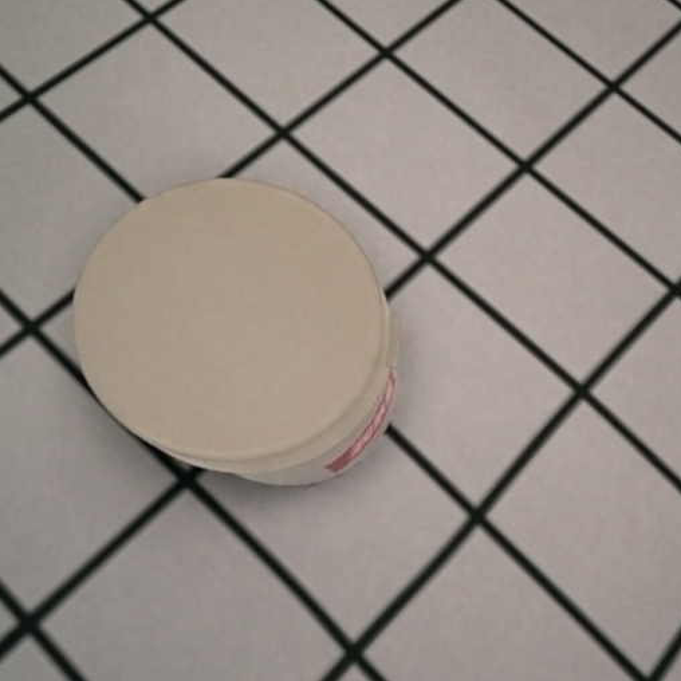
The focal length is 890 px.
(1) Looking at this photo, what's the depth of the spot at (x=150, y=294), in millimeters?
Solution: 152 millimetres.
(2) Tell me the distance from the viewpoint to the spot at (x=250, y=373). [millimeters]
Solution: 149 millimetres.
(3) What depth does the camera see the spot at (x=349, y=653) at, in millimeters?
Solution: 170 millimetres.
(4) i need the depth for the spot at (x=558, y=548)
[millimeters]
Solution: 182 millimetres.
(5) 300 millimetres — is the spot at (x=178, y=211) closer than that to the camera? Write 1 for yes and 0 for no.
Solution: 1
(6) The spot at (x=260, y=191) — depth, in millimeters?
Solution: 162 millimetres.
